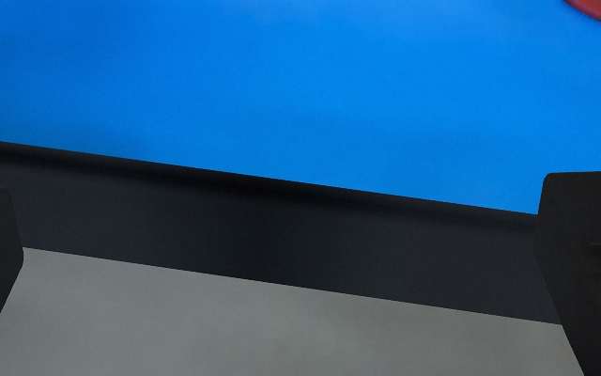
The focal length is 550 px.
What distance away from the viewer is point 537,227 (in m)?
0.093

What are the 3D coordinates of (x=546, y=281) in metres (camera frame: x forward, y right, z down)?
(0.090, 0.040, 0.015)

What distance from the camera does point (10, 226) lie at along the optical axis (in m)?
0.093

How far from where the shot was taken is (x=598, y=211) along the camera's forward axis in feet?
0.243

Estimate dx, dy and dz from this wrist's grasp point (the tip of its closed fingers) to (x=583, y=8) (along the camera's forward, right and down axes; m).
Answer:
(0.150, 0.129, -0.084)

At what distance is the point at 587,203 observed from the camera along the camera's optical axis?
0.253 feet

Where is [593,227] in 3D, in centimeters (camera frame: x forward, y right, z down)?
(7.5, 4.0, 0.5)

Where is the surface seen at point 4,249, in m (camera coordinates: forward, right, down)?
(0.091, -0.049, 0.010)

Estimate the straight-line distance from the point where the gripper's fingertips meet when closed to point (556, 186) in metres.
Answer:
0.045

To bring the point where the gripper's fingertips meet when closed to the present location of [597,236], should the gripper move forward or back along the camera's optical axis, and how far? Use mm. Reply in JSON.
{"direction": "back", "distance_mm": 20}

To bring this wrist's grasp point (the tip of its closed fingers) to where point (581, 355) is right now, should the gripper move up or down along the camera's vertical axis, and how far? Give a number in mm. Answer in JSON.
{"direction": "down", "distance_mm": 19}

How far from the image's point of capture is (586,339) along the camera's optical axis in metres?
0.078

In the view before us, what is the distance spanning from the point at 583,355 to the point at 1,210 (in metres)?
0.092

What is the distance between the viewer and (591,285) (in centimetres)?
7.8

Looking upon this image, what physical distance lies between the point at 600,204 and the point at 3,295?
0.300 feet

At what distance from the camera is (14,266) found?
9.4 centimetres

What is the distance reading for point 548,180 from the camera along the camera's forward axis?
8.9 centimetres

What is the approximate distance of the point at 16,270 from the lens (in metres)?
0.095

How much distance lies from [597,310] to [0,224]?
0.091m

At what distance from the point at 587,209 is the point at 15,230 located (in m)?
0.090

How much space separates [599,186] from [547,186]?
0.016 meters

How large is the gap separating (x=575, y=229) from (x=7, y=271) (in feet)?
0.294
